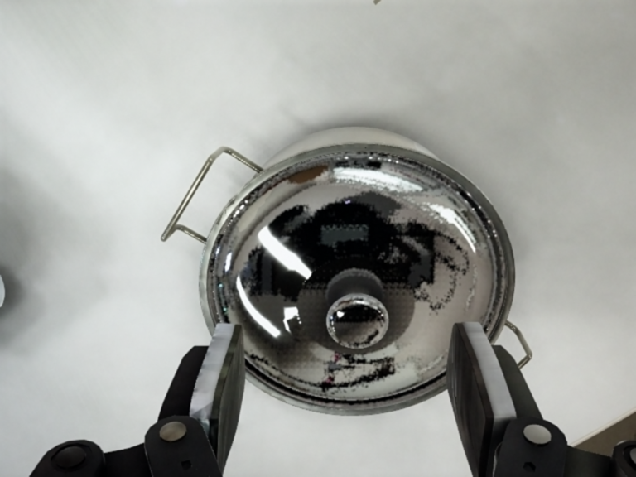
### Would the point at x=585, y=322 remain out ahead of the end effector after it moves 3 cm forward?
yes

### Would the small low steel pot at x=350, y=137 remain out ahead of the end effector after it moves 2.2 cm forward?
yes

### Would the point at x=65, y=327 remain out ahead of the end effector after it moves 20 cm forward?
no

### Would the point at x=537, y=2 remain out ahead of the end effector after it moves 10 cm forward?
no

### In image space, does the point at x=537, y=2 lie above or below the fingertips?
above

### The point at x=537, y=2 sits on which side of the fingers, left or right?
right

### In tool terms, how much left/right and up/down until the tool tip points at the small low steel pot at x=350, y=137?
right 0.3 cm, up 4.4 cm

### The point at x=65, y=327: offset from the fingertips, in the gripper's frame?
left 11.0 cm, down 4.0 cm, forward 6.3 cm

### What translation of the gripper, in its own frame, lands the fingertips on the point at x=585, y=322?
right 9.9 cm, down 3.6 cm, forward 6.0 cm

